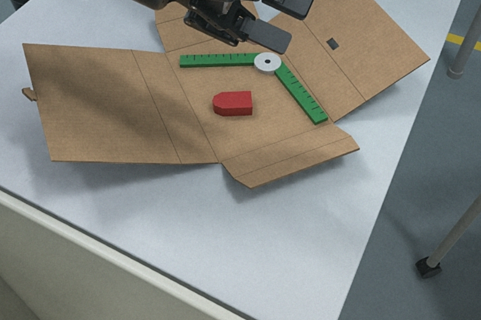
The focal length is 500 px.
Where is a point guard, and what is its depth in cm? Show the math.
Position in the image: (241, 105)
Edges: (212, 104), (251, 103)
Apparent size = sqrt((251 - 212)^2 + (104 - 103)^2) = 39 px
Actual size ≈ 4.9 cm
Depth = focal length * actual size / apparent size = 500 * 4.9 / 39 = 62.8 cm
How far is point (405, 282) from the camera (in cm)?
127.6
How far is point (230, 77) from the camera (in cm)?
67.5
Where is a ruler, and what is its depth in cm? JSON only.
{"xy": [294, 86], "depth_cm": 65.5}
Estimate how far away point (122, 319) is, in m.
0.654
